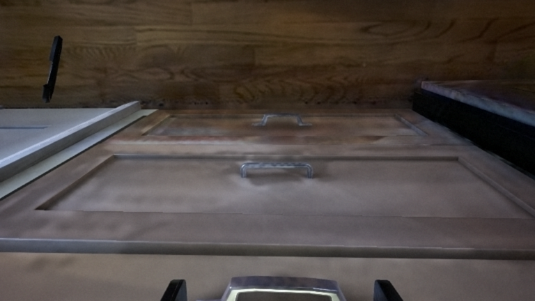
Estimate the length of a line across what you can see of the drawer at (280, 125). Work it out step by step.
Actual size ≈ 67.5 cm
Opposite edges: (130, 125), (442, 127)
Apparent size = √((442 - 130)² + (127 - 125)²) = 312 px
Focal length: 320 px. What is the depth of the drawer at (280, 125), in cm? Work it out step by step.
Distance from the camera = focal length × actual size / apparent size = 320 × 67.5 / 312 = 69.2 cm
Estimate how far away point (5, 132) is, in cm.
78.5
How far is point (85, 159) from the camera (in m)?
0.519
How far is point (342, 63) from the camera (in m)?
0.941
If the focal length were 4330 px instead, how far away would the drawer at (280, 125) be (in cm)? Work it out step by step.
Distance from the camera = focal length × actual size / apparent size = 4330 × 67.5 / 312 = 936.8 cm
